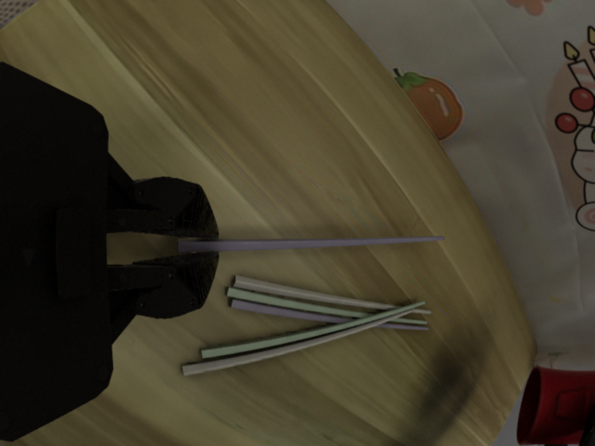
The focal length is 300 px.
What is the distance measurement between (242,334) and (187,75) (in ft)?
0.761

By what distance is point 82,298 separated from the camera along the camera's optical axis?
2.43 inches

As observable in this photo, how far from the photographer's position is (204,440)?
8.64 inches

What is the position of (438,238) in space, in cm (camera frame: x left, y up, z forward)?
(-13.8, -1.6, 27.5)

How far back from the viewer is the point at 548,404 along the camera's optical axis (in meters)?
0.186

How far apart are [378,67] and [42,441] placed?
54.1 cm

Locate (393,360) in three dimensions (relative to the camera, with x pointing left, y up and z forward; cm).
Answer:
(-10.9, -15.7, 31.1)

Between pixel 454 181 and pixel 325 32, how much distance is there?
0.253 m

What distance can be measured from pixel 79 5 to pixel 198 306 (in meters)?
0.308

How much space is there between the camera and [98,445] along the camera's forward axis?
0.178 meters

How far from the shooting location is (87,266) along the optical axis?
6.2 centimetres

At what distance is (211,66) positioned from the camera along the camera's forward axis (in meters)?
0.247

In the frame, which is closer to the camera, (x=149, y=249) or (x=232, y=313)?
(x=149, y=249)

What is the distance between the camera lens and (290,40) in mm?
283

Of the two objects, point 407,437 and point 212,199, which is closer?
point 212,199

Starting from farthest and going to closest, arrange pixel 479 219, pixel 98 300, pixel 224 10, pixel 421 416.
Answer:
pixel 479 219, pixel 421 416, pixel 224 10, pixel 98 300

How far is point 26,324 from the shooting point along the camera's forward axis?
0.044 m
